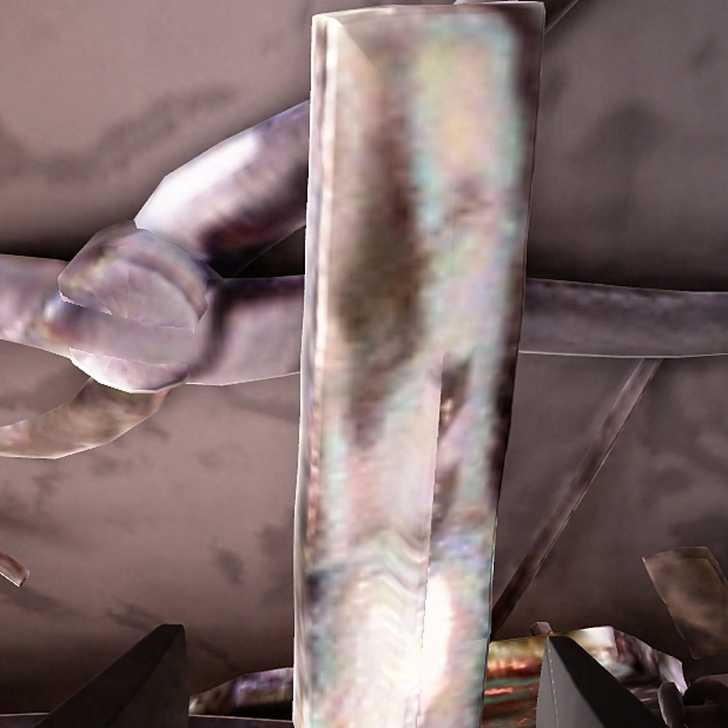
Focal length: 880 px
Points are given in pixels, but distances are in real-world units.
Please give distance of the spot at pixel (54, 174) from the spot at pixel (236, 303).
Approx. 1 inch.
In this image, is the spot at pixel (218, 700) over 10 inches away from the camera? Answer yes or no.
No.
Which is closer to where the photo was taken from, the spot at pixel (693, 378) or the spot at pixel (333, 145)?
The spot at pixel (333, 145).
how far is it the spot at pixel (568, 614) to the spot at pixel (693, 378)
Approx. 2 inches.
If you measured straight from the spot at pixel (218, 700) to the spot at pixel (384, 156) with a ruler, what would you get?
Approx. 4 inches.
